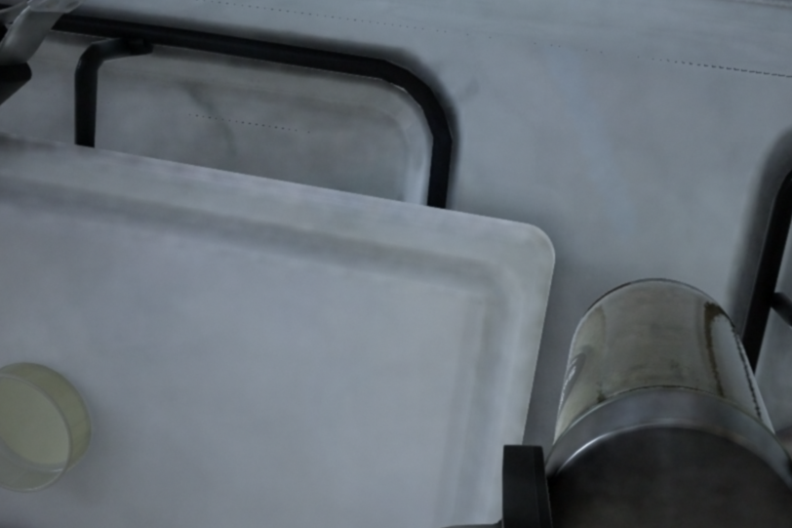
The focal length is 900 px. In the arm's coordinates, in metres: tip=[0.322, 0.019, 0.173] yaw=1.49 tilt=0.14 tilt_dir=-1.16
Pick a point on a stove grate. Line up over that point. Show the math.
Stove grate: at (135, 41)
Where the gripper would land: (646, 352)
Offset right in the picture ≈ -0.171 m
Offset up in the picture ≈ 0.076 m
Picture right, in the arm's axes = (cos(yaw), sin(yaw)) = (cos(1.49), sin(1.49)) = (0.081, 0.997)
Picture up, in the arm's axes = (-sin(yaw), cos(yaw)) = (-0.997, 0.081)
Move = offset right × picture right + offset up × picture up = -0.171 × (0.081, 0.997) + 0.076 × (-0.997, 0.081) = (-0.090, -0.164) m
New position = tip + move = (0.322, 0.019) + (-0.090, -0.164) = (0.232, -0.145) m
Distance to move = √((-0.090)² + (-0.164)²) = 0.187 m
Lined up already (within 0.02 m)? 0.187 ≥ 0.02, so no
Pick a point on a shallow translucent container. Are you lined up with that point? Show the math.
Shallow translucent container: at (10, 415)
Where the gripper would land: (646, 352)
Offset right in the picture ≈ -0.209 m
Offset up in the picture ≈ -0.045 m
Picture right, in the arm's axes = (cos(yaw), sin(yaw)) = (cos(1.49), sin(1.49)) = (0.081, 0.997)
Picture up, in the arm's axes = (-sin(yaw), cos(yaw)) = (-0.997, 0.081)
Move = offset right × picture right + offset up × picture up = -0.209 × (0.081, 0.997) + (-0.045) × (-0.997, 0.081) = (0.028, -0.212) m
New position = tip + move = (0.322, 0.019) + (0.028, -0.212) = (0.350, -0.193) m
Distance to move = √(0.028² + (-0.212)²) = 0.214 m
Lined up (within 0.02 m)? 0.214 ≥ 0.02, so no
